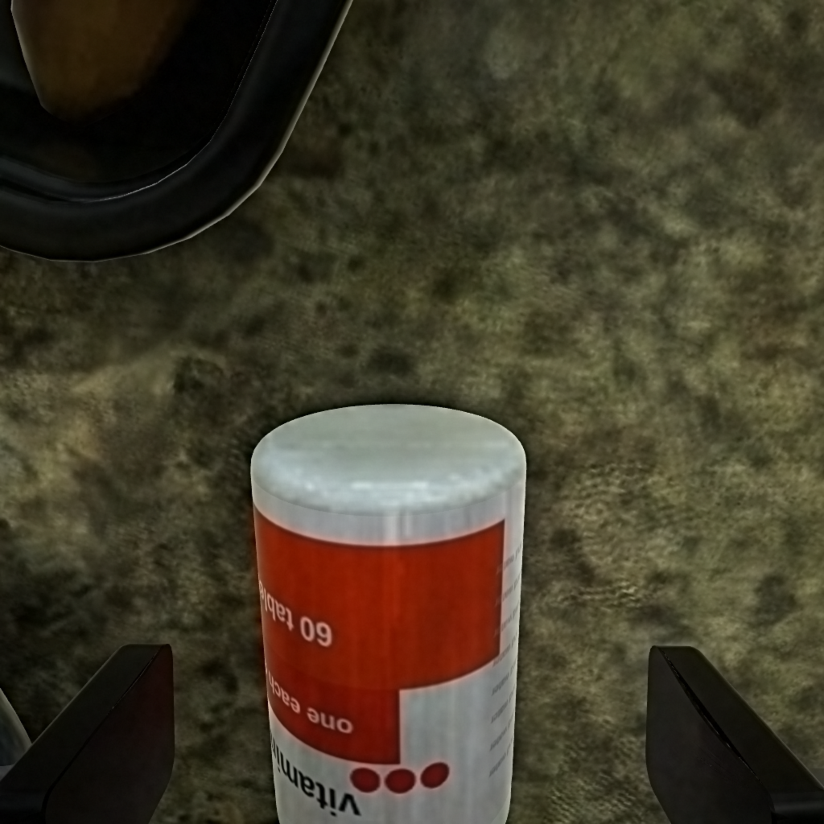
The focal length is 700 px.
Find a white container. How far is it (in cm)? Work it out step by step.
Pixel: (354, 715)
Edges: (261, 613), (519, 613)
Size in the image = 519 − 261 = 258 px
Real size ≈ 4.6 cm
Distance = focal length × real size ÷ size in the image = 700 × 4.6 ÷ 258 = 12.5 cm
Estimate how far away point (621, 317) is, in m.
0.146
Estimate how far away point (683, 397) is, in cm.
15.0
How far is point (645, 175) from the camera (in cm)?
13.8
